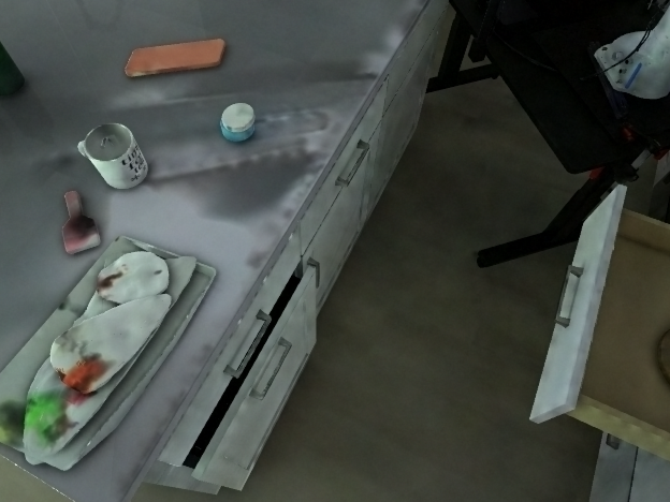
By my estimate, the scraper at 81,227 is 88 cm from the camera.
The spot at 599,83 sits 140 cm from the camera.
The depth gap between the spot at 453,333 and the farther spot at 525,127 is 52 cm.
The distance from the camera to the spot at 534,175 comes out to 219 cm.
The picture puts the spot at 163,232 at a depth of 89 cm.
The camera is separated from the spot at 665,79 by 128 cm.
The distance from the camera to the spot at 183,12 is 121 cm.
